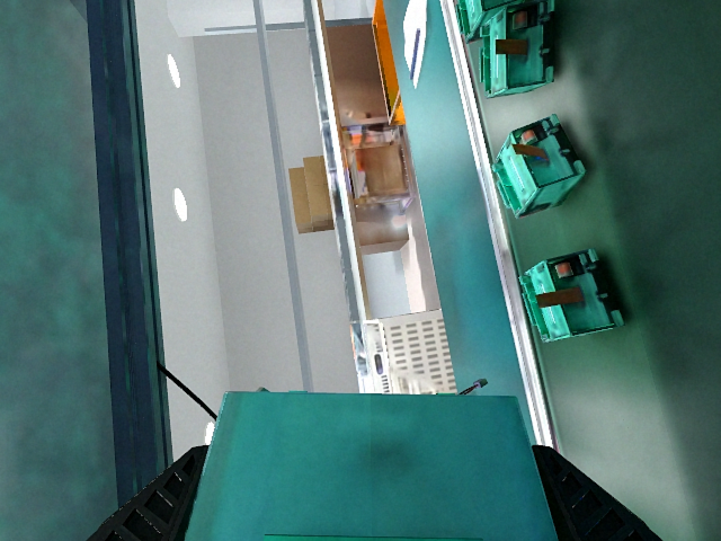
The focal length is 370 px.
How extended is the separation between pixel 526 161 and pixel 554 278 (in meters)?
0.115

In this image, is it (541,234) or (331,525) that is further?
(541,234)

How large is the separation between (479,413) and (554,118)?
35.7 centimetres

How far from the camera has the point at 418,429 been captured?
8.7 centimetres

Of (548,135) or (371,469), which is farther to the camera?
(548,135)

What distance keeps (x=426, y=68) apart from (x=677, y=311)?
1.933 ft

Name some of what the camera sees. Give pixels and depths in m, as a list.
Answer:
- green module (516,32): 0.357 m
- white paper (415,20): 0.703 m
- black cord (202,404): 0.409 m

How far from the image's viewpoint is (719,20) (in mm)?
220

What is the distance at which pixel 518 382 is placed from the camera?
0.514 metres

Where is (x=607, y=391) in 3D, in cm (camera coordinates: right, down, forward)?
(23.7, 11.6, 35.7)

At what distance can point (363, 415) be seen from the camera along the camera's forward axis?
0.293 feet

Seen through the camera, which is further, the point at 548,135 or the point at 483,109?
the point at 483,109

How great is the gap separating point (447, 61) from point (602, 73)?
1.095 ft

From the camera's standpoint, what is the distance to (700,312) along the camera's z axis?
0.845 ft

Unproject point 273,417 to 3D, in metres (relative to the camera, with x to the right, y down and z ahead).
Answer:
(-0.021, 0.035, 0.089)

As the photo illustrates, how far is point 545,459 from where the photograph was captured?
88 millimetres

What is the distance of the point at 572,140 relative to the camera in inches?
13.91

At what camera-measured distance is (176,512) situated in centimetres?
7.8
